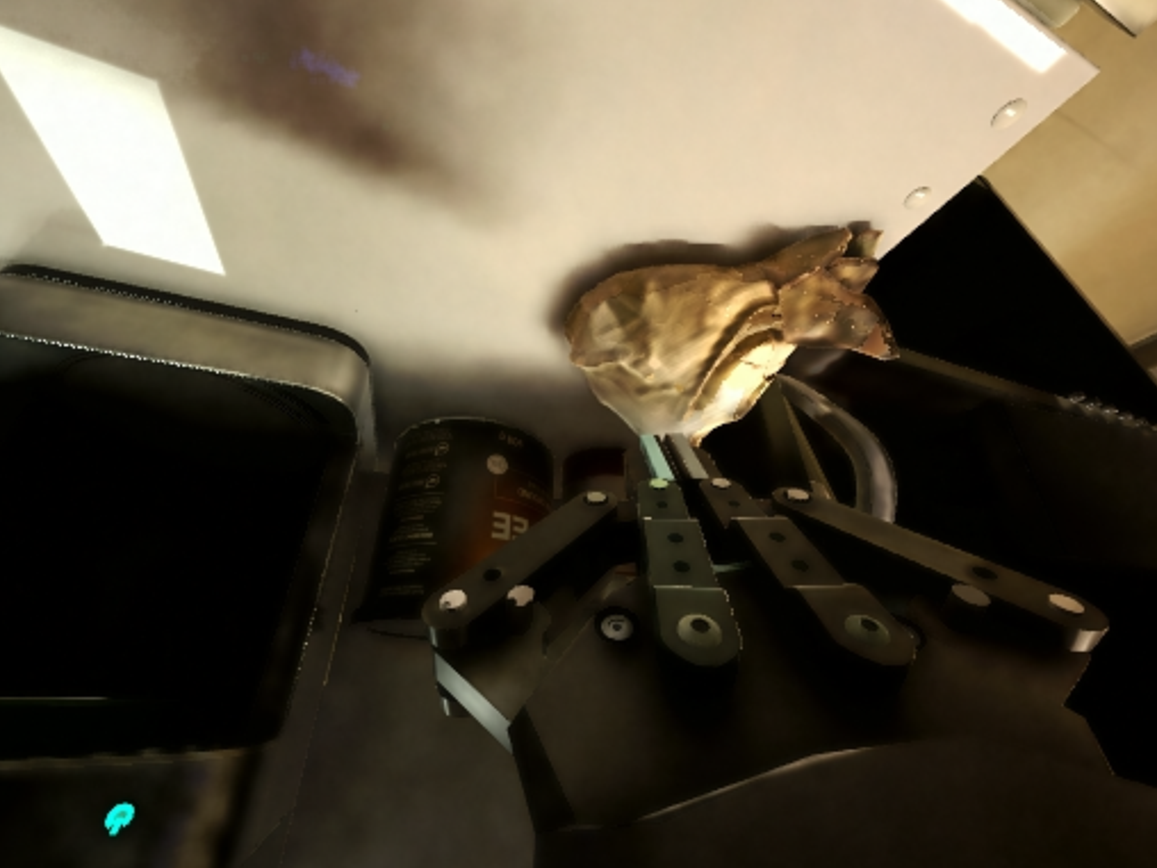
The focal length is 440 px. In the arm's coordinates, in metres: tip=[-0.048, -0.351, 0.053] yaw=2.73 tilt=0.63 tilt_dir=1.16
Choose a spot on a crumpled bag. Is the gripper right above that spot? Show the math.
Crumpled bag: at (684, 347)
Going straight down, the gripper lands at: (634, 243)
Error right in the picture ≈ 0.025 m
Error up in the picture ≈ -0.028 m
Picture right, in the arm's axes = (cos(yaw), sin(yaw)) = (cos(2.73), sin(2.73)) = (-0.916, 0.400)
Picture up, in the arm's axes = (-sin(yaw), cos(yaw)) = (-0.400, -0.916)
Move = error right × picture right + error up × picture up = 0.025 × (-0.916, 0.400) + (-0.028) × (-0.400, -0.916) = (-0.012, 0.036) m
Target = tip + move = (-0.048, -0.351) + (-0.012, 0.036) = (-0.060, -0.315) m
Distance to move = √((-0.012)² + 0.036²) = 0.038 m
Lined up (within 0.02 m)? 0.038 ≥ 0.02, so no
